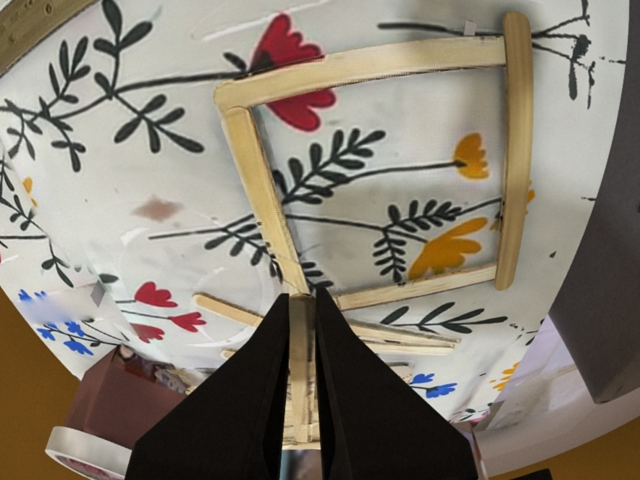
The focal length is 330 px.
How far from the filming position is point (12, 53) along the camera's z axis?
0.08 meters

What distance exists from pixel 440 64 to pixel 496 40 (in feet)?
0.08

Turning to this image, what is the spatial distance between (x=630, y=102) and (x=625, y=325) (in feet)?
0.64

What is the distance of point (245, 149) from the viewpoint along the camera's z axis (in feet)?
0.38

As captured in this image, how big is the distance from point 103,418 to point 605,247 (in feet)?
1.39

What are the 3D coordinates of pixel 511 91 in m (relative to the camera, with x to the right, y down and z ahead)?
(0.072, -0.056, 0.103)

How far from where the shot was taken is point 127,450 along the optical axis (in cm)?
14.7

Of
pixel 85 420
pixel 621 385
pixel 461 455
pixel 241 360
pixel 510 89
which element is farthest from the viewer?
pixel 621 385

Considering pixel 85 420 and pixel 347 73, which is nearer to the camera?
pixel 347 73

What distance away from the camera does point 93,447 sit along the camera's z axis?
13.5 centimetres

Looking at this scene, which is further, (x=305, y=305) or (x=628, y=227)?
(x=628, y=227)

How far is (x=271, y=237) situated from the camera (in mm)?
139

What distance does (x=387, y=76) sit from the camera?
0.10 meters

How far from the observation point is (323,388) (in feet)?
0.31

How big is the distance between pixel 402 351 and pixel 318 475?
35.3 cm

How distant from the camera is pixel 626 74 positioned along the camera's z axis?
0.17 metres

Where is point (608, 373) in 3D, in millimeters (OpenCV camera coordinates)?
(278, 126, 217)
